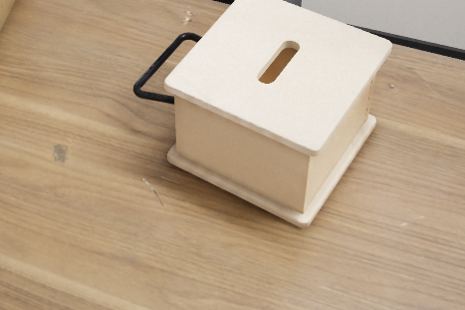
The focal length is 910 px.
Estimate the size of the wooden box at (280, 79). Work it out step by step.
Actual size ≈ 18.3 cm
Edges: (226, 190), (314, 12)
Size in pixels = √((314 − 226)² + (190 − 12)²) = 199 px
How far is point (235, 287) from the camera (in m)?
0.785
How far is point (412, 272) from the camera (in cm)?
77.9
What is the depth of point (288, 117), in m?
0.765
